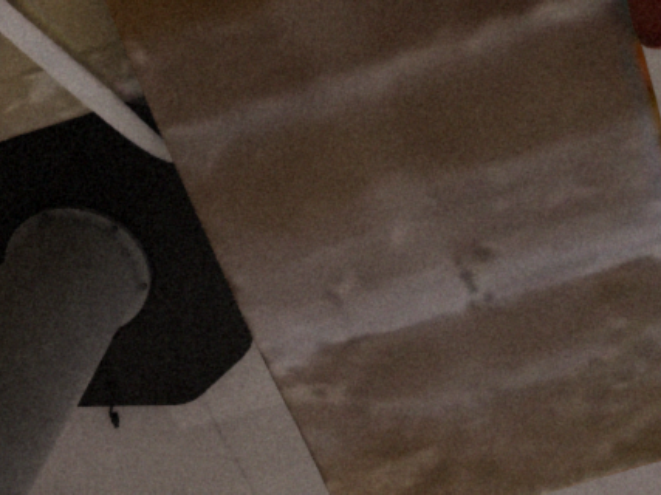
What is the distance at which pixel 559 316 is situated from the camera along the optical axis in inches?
9.79

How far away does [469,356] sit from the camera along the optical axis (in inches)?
10.05

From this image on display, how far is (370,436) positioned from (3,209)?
3.224ft

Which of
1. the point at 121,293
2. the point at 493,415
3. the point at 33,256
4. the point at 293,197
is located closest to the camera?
the point at 293,197

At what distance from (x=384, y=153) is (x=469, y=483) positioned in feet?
0.442

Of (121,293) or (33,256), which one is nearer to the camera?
(33,256)

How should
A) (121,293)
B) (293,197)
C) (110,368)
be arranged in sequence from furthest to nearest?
(110,368)
(121,293)
(293,197)

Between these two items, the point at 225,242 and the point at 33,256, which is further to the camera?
the point at 33,256

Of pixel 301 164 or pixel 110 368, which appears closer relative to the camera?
pixel 301 164

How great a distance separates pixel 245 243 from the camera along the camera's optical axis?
235mm

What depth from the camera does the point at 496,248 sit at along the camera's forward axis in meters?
0.237

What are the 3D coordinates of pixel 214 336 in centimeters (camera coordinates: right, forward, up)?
(-18.3, 119.9, -14.0)

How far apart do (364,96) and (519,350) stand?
0.103 metres

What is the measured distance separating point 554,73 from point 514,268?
2.47 inches

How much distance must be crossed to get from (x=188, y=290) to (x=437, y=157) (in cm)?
97.8

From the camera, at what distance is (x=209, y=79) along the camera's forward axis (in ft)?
0.697

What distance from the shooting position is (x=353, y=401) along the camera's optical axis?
0.862 feet

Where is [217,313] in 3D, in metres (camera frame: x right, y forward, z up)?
(-0.175, 1.180, -0.102)

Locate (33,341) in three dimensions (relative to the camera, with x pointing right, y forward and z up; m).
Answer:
(-0.331, 0.853, -0.104)

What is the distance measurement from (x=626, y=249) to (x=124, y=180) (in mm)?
939

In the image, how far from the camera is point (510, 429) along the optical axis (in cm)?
27.0

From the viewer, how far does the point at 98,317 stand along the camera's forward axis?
981 mm

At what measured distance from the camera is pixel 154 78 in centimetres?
21.3
